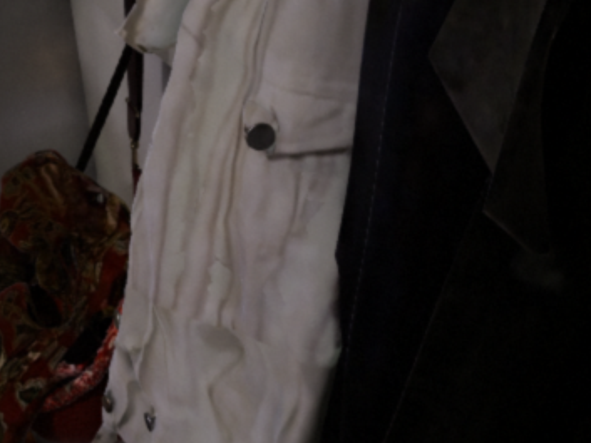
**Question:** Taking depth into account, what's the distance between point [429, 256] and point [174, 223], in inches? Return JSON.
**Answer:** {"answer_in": 7.1}

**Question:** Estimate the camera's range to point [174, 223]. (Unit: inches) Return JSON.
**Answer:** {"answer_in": 20.1}

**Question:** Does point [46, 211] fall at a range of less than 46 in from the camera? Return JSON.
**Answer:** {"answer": true}

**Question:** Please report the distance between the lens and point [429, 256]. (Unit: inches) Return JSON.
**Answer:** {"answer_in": 16.1}

